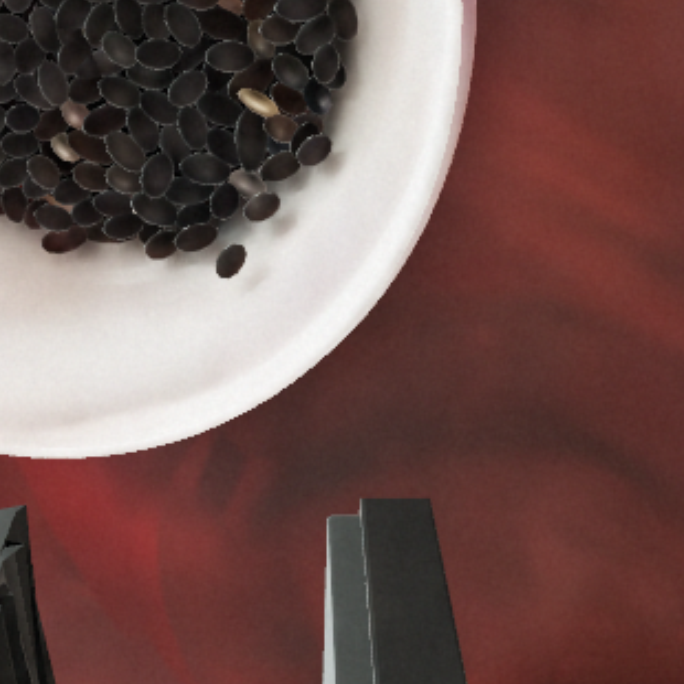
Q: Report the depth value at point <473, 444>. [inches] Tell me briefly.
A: 8.7 inches from the camera.
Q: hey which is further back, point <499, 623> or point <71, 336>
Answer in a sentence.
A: I'd go with point <499, 623>.
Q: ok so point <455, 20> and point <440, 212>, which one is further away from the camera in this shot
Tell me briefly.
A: Point <440, 212>, by depth.
